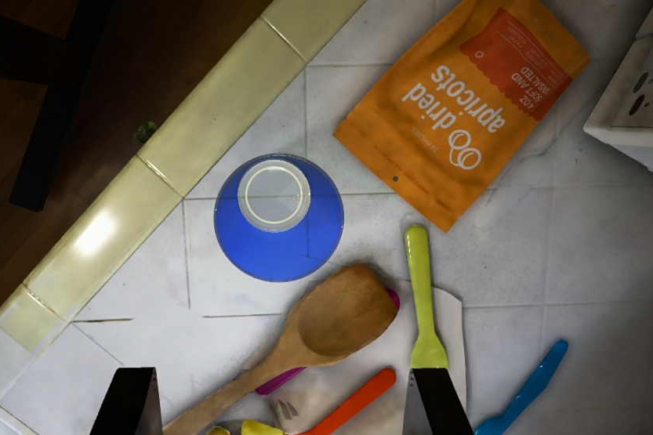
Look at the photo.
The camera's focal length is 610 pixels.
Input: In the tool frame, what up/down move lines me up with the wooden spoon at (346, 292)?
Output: 192 millimetres down.
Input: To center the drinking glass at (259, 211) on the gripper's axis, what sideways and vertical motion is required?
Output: 18 millimetres to the left / 121 millimetres down.
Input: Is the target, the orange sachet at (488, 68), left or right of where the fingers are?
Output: Right.
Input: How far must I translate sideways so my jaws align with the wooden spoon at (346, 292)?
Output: 59 millimetres to the right.
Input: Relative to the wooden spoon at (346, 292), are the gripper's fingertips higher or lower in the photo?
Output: Lower.
